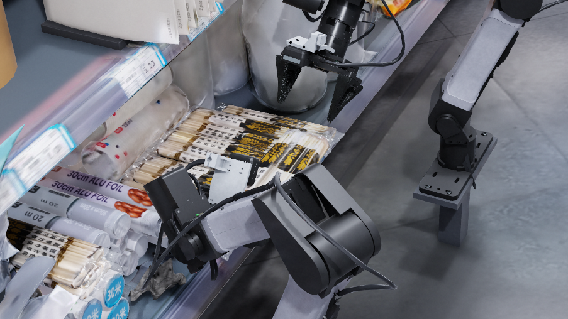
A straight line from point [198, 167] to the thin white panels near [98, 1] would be 0.41 meters long.
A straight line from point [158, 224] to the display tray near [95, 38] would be 0.30 meters long.
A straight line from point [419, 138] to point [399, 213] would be 0.25 meters long.
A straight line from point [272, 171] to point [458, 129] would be 0.34 meters long.
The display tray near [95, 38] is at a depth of 1.47 meters.
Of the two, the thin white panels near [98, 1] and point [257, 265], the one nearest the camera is the thin white panels near [98, 1].
